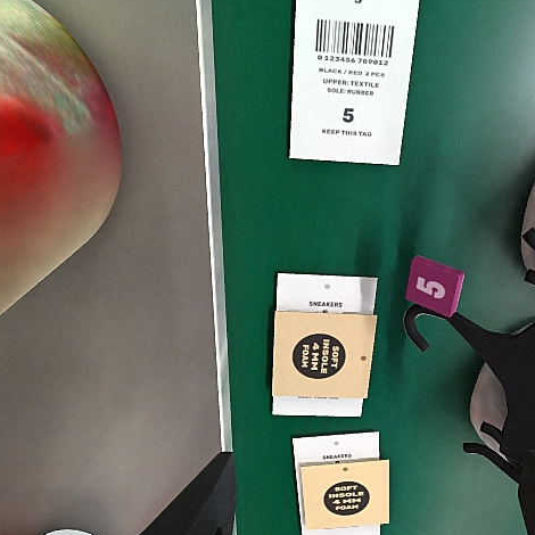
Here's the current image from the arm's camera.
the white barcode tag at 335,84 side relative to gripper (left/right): left
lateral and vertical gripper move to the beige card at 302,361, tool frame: 26 mm to the left; 49 mm down
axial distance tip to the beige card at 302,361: 115 mm
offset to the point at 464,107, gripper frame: 44 mm to the right; 69 mm up; 125 mm forward
